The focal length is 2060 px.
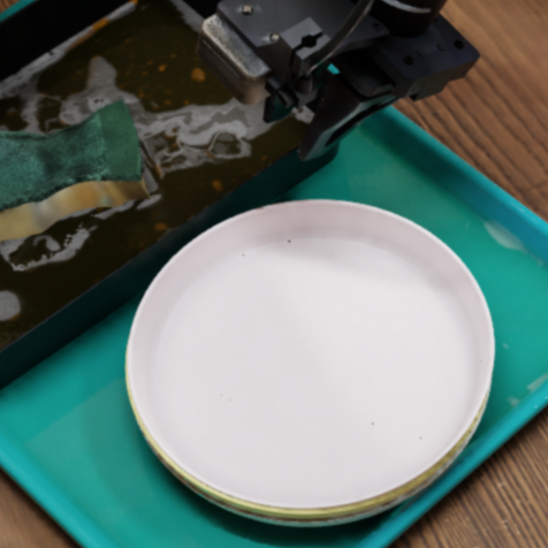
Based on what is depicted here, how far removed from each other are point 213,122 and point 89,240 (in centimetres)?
10.4

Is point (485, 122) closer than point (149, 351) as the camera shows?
No

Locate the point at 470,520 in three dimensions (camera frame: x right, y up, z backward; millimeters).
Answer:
(97, -122, -1017)

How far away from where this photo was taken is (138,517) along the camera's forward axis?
1.025m

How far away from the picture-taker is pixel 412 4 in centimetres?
99.2

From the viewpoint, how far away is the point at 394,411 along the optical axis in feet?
3.384

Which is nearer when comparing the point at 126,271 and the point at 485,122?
the point at 126,271

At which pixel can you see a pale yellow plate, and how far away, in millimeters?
(274, 512), 986 millimeters

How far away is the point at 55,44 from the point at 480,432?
0.354 m

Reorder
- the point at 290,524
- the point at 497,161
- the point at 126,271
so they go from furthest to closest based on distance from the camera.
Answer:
1. the point at 497,161
2. the point at 126,271
3. the point at 290,524

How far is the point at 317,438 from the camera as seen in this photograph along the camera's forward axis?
102.6 centimetres

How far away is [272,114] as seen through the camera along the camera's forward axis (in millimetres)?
1076

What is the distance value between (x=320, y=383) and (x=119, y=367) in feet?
0.360

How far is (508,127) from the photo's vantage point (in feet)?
3.820

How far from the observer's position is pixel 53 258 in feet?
3.654

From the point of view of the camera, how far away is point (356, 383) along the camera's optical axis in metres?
1.043

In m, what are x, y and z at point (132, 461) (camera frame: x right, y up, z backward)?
(-0.071, -0.094, -1.044)

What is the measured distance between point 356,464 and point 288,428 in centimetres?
4.0
